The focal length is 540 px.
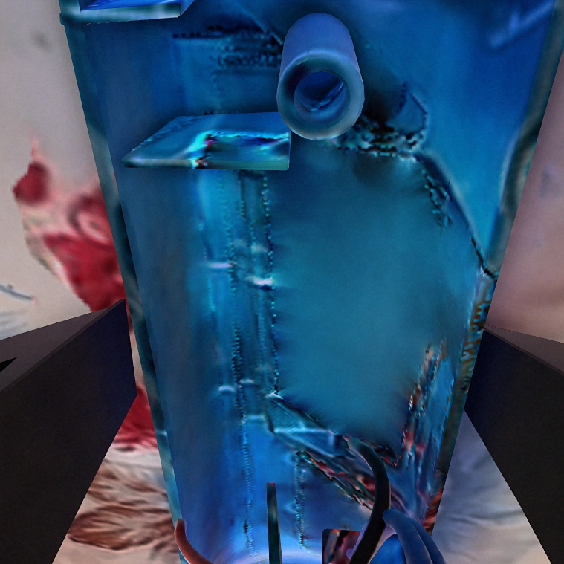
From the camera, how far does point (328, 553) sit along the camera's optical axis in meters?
0.086

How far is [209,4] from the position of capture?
0.053m

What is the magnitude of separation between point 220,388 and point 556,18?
63mm

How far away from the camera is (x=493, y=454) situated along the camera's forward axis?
0.216ft

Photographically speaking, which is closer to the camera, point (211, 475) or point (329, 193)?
point (329, 193)

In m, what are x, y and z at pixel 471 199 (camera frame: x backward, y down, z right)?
(-0.055, -0.009, 0.020)

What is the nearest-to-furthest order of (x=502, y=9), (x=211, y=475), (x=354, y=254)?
(x=502, y=9), (x=354, y=254), (x=211, y=475)

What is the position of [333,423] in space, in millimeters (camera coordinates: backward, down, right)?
(-90, 24, 9)

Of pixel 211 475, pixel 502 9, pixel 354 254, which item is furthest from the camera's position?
pixel 211 475

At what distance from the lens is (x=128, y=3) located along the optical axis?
0.042 metres

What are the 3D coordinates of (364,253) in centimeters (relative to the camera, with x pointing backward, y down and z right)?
(-7.0, -0.4, 1.1)

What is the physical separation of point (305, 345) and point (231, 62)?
0.041 m

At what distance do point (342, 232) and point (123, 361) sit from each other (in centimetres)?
3.4

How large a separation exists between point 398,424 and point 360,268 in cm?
2.7

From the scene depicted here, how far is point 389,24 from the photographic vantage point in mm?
54

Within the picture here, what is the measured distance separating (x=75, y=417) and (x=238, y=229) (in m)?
0.029

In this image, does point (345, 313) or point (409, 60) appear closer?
point (409, 60)

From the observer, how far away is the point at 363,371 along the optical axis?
8.2 cm

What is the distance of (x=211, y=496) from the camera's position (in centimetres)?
9.3

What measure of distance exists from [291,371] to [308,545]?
53 mm

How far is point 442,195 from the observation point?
6.0cm

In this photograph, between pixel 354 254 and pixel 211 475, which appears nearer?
pixel 354 254

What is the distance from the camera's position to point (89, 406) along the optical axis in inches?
2.50
